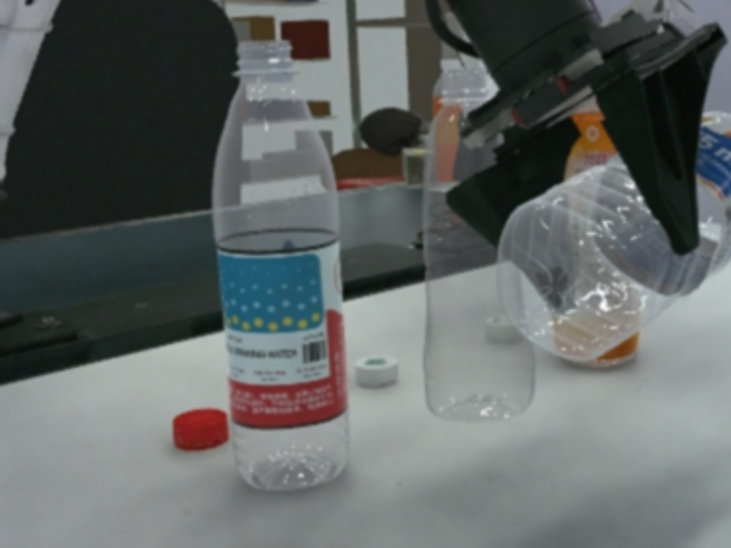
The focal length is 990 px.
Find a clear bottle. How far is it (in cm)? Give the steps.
Position in the image: (277, 352)
Opposite edges: (262, 40), (296, 488)
Size in pixels = sqrt((296 - 262)^2 + (488 - 40)^2) = 449 px
Physical size ≈ 22.4 cm
Distance = focal length * physical size / size in pixels = 990 * 22.4 / 449 = 49.4 cm
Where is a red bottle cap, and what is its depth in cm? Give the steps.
Position in the image: (206, 423)
Opposite edges: (173, 433), (228, 426)
Size in pixels = sqrt((228 - 173)^2 + (433 - 426)^2) = 55 px
Physical size ≈ 3.1 cm
Distance = focal length * physical size / size in pixels = 990 * 3.1 / 55 = 55.8 cm
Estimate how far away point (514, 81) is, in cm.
45.4
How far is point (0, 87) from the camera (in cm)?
64.0
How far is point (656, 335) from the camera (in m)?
0.773
